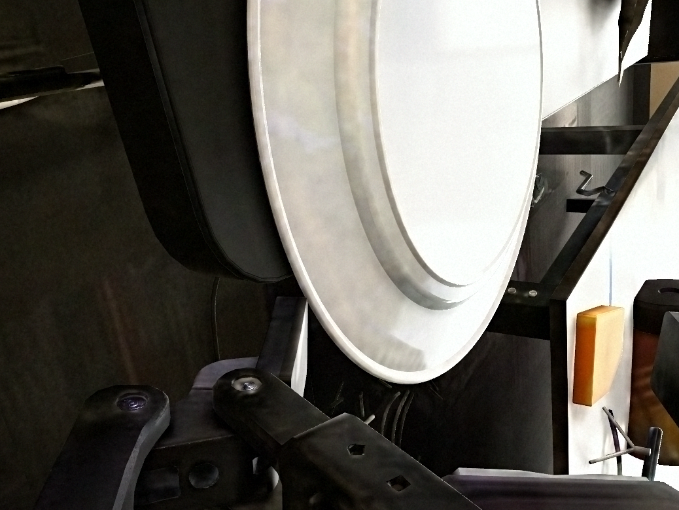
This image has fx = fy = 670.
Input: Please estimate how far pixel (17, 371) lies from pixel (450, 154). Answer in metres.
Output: In the real scene, pixel (17, 371) and pixel (450, 154) are separated by 0.829 m, point to point.
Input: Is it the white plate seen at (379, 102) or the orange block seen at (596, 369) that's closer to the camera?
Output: Measured from the camera, the closer of the white plate seen at (379, 102) and the orange block seen at (596, 369) is the white plate.
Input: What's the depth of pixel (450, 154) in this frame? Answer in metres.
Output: Measured from the camera, pixel (450, 154) is 0.196 m away.
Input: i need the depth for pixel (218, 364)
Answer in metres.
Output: Looking through the camera, pixel (218, 364) is about 0.134 m away.
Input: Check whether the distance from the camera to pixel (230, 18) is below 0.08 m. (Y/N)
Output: N
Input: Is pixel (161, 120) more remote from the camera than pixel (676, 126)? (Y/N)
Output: N
